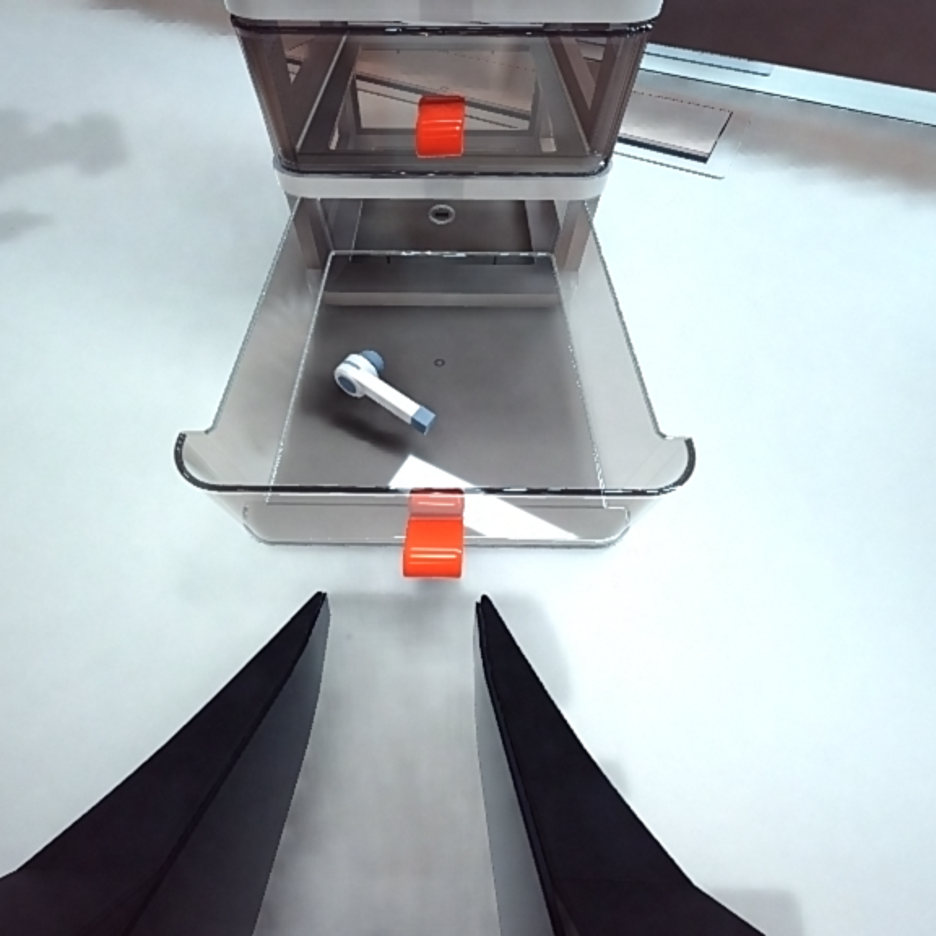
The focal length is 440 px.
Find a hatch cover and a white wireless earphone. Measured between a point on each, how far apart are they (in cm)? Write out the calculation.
Hatch cover: pixel (704, 132), depth ≈ 30.7 cm
White wireless earphone: pixel (356, 371), depth ≈ 15.7 cm
Difference across the image ≈ 29.4 cm
Depth difference = 30.7 - 15.7 = 15.0 cm
Distance = √(difference across the image² + depth difference²) = √(29.4² + 15.0²) = 33.0 cm
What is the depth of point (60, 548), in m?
0.14
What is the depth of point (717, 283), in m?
0.22
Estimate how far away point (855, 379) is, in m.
0.19
